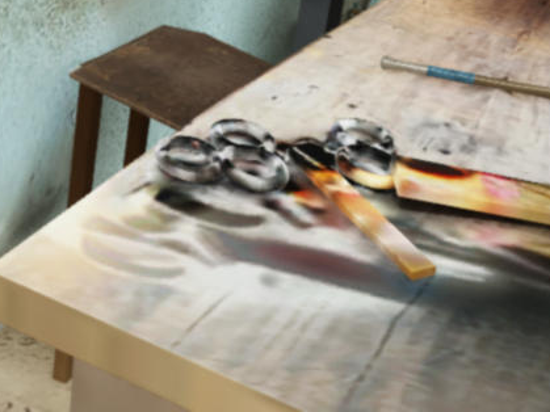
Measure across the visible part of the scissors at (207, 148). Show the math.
Actual span ≈ 8.3 cm
Endpoints: (158, 141), (282, 160)
Span in pixels = sqrt((282 - 158)^2 + (160 - 141)^2) = 125 px
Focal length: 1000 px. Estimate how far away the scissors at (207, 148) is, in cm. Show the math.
Depth = focal length * actual span / span in pixels = 1000 * 8.3 / 125 = 66.4 cm
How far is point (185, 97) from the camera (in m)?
1.51
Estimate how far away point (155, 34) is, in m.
1.67
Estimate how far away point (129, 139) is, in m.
1.73
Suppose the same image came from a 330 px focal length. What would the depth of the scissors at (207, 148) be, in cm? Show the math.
Depth = focal length * actual span / span in pixels = 330 * 8.3 / 125 = 21.9 cm
